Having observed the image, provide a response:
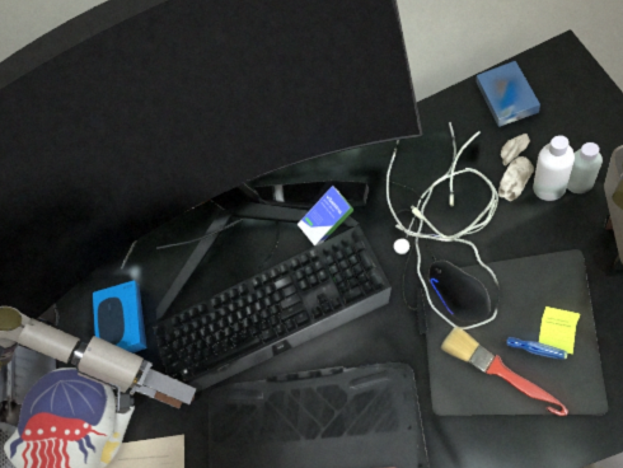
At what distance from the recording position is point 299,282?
37.69 inches

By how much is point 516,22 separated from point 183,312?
0.875m

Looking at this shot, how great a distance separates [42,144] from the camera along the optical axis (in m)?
0.764

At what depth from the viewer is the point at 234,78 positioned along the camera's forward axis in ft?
2.555

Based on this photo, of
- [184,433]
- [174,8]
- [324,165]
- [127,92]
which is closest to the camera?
[174,8]

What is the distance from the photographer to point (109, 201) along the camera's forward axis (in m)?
0.892

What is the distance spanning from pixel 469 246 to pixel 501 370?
0.221 meters

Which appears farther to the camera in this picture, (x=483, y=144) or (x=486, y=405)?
(x=483, y=144)

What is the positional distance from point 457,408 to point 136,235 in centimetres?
62.6

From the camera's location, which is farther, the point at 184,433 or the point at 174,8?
the point at 184,433

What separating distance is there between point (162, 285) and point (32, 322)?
0.959 ft

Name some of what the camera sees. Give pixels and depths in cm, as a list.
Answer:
- computer equipment (1, 172): 76.4 cm
- yellow sticky note (552, 319): 84.4 cm
- black keyboard (315, 299): 95.7 cm
- black laptop (267, 462): 85.0 cm

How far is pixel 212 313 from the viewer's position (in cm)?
97.6

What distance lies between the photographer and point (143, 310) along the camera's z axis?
1065 mm

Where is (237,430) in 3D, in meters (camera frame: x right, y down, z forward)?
(-0.125, 0.330, 0.887)

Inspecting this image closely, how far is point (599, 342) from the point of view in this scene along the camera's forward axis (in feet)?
2.680

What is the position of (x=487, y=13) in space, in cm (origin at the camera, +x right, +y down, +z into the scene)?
(33.9, -42.5, 105.7)

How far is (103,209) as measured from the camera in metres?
0.897
